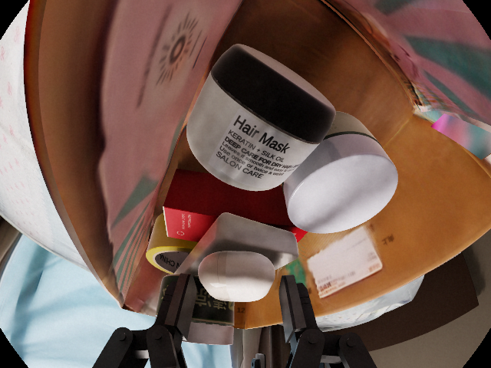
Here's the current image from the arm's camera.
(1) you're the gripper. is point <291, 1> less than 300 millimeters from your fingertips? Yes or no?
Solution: Yes
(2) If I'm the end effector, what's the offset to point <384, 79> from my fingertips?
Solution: 89 millimeters right; 124 millimeters up; 34 millimeters forward
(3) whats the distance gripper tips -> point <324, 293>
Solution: About 81 millimeters
